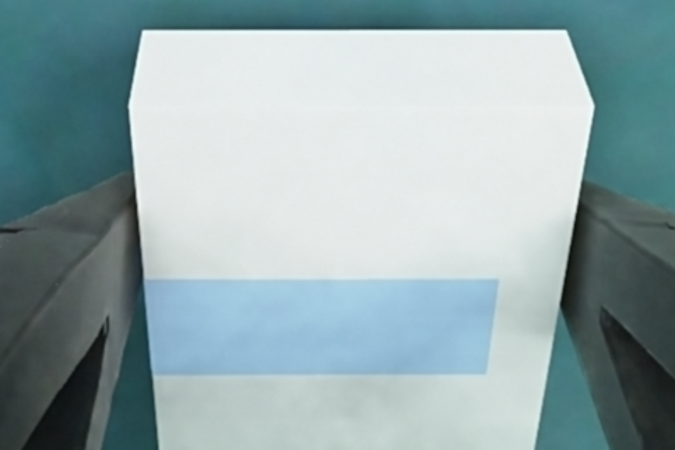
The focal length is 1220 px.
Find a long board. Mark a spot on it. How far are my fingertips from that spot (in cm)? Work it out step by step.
Where the fingertips would meet: pixel (349, 141), depth ≈ 16.0 cm
Long board: pixel (421, 329), depth ≈ 15.6 cm
Ahead = object depth - fingertip depth = 15.6 - 16.0 = -0.4 cm
Right of the fingertips ≈ 0.9 cm
Down from the fingertips ≈ 2.4 cm
Total distance = √(ahead² + right² + down²) = √((-0.4)² + 0.9² + 2.4²) = 2.6 cm
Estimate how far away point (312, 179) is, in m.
0.142
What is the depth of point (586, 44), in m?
0.171
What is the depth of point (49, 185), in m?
0.186
